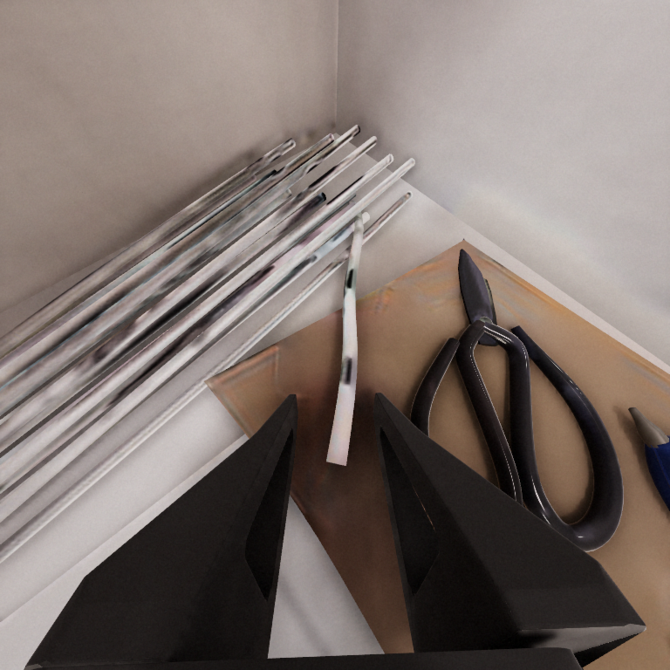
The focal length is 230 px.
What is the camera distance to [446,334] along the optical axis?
12.8cm

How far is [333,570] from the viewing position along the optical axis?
0.335 feet

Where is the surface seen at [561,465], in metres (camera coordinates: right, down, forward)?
(0.104, 0.060, 0.104)

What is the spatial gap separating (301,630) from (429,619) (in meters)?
0.076

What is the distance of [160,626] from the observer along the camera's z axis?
0.097 ft

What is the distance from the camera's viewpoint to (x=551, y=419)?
0.111 m

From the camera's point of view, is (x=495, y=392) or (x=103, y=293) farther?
(x=103, y=293)

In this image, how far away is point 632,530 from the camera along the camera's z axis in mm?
95

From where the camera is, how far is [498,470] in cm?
9.9

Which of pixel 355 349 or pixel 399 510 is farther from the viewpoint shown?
pixel 355 349

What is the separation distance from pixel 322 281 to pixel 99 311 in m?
0.130

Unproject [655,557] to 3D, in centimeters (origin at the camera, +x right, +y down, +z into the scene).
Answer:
(13.0, 9.0, 9.2)

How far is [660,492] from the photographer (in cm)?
9.8

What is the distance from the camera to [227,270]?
0.492 feet

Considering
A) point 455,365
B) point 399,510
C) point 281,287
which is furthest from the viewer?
point 281,287

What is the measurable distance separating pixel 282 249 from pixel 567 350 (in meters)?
0.173

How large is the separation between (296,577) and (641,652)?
13.1cm
